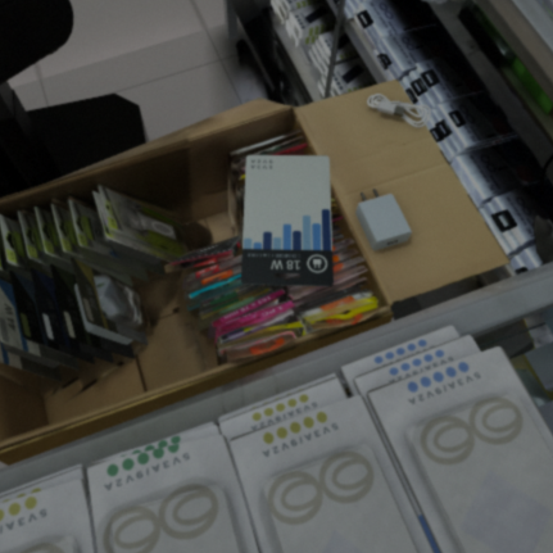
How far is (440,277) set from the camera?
2.275 ft

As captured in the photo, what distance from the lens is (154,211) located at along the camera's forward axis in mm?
881

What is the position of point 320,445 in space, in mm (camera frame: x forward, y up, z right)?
(455, -131, 33)

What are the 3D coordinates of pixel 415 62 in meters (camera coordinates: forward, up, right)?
(1.144, 0.423, 0.271)

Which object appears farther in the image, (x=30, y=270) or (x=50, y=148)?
(x=50, y=148)

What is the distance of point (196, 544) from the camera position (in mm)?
416

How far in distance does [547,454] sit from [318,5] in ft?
4.91

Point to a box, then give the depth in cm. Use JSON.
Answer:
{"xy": [488, 119], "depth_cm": 108.6}

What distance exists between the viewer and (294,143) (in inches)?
30.59

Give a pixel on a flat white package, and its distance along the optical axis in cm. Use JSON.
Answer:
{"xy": [466, 480], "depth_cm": 43.9}

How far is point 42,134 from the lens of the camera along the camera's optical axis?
1.55 m

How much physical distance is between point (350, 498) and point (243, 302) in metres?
0.32

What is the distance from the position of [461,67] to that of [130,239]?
0.75 metres

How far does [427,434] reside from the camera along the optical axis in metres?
0.45

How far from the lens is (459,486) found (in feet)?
1.43

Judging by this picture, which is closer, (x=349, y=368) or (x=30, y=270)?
(x=349, y=368)

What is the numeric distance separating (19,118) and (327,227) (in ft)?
2.65

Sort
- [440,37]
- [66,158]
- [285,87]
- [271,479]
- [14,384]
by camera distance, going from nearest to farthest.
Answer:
1. [271,479]
2. [14,384]
3. [440,37]
4. [66,158]
5. [285,87]

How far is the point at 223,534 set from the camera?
1.374ft
